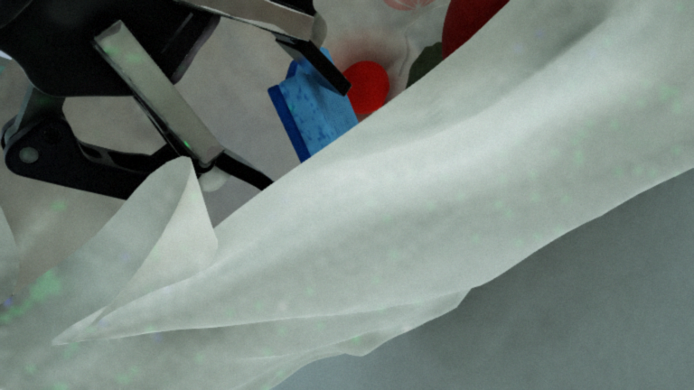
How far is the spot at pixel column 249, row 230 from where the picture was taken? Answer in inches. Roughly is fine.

5 in

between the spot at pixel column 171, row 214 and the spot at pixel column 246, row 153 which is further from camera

the spot at pixel column 246, row 153

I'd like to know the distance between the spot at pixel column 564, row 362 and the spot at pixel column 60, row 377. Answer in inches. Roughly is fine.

7 in

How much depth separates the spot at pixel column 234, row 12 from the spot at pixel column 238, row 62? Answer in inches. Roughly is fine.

7 in

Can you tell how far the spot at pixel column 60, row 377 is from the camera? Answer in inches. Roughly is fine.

5 in

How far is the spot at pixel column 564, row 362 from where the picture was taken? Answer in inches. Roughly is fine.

7 in

